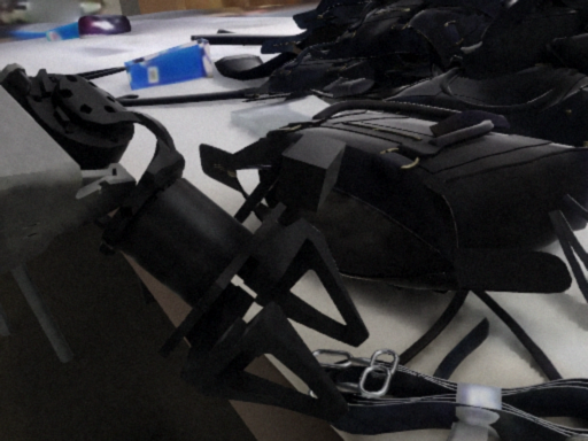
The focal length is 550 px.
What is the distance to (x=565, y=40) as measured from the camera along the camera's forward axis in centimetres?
69.2

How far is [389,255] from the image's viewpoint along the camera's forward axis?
50.8cm

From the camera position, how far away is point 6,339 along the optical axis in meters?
1.840

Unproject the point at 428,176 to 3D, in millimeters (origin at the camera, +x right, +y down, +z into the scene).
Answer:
(103, -34, 420)

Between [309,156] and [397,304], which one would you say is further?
[397,304]

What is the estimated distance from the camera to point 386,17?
1013 mm

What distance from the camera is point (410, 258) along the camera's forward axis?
0.496 meters

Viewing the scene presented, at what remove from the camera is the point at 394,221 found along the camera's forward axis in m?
0.419

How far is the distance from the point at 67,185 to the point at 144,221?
50 millimetres

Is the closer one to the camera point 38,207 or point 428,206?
point 38,207

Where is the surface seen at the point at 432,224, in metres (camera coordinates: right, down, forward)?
(0.101, 0.003, 0.404)

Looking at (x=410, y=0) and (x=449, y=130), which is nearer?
(x=449, y=130)

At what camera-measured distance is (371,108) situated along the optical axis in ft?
2.039

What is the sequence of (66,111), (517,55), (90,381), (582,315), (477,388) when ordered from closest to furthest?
(66,111) < (477,388) < (582,315) < (517,55) < (90,381)

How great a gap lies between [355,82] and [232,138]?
234 millimetres

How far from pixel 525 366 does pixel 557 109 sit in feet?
1.327

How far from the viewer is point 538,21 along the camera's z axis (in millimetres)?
751

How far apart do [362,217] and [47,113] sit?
36.8cm

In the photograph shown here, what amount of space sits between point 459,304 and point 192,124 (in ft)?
2.595

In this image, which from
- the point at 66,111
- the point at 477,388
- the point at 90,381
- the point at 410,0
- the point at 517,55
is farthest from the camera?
the point at 90,381

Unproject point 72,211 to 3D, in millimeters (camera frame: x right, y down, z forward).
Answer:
(-115, -4, 288)

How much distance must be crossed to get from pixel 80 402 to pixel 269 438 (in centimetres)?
120.6

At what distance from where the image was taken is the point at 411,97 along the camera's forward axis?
0.757m
